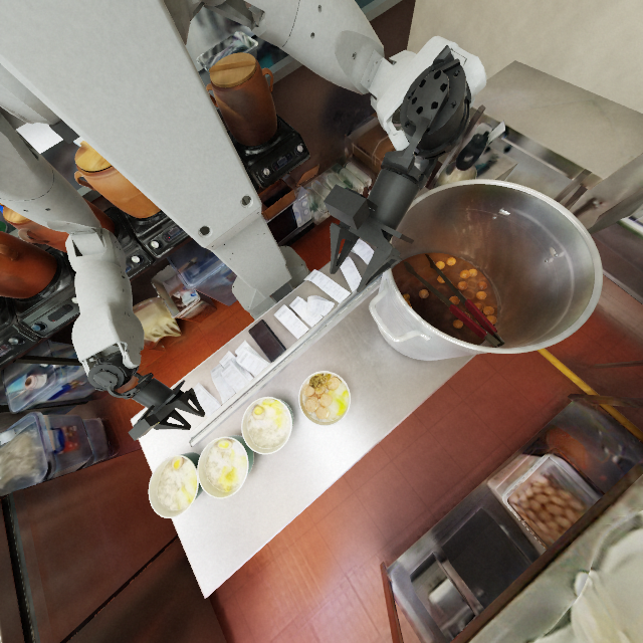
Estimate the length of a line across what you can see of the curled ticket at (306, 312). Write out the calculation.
Real span ≈ 12.8 cm
Opposite edges: (294, 299), (316, 322)
Span in pixels = sqrt((316 - 294)^2 + (322 - 299)^2) = 32 px
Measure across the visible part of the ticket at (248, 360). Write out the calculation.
Real span ≈ 10.4 cm
Opposite edges: (240, 353), (261, 370)
Span in pixels = sqrt((261 - 240)^2 + (370 - 353)^2) = 27 px
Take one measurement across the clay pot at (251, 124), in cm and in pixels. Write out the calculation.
Real span ≈ 25.4 cm
Opposite edges: (223, 116), (272, 96)
Span in pixels = sqrt((272 - 223)^2 + (116 - 96)^2) = 53 px
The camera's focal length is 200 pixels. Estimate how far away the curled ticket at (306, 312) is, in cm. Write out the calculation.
Distance = focal length * real span / span in pixels = 200 * 12.8 / 32 = 80.0 cm
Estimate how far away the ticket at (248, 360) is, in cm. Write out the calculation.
Distance = focal length * real span / span in pixels = 200 * 10.4 / 27 = 77.0 cm
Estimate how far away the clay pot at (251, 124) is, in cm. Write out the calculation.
Distance = focal length * real span / span in pixels = 200 * 25.4 / 53 = 95.8 cm
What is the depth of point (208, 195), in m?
0.419
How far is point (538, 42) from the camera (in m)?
1.056
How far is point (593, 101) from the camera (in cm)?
101.0
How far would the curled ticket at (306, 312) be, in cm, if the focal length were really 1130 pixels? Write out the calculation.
Distance = focal length * real span / span in pixels = 1130 * 12.8 / 32 = 452.0 cm
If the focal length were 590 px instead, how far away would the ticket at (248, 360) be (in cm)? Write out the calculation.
Distance = focal length * real span / span in pixels = 590 * 10.4 / 27 = 227.3 cm
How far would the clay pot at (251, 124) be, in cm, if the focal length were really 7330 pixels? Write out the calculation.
Distance = focal length * real span / span in pixels = 7330 * 25.4 / 53 = 3512.9 cm
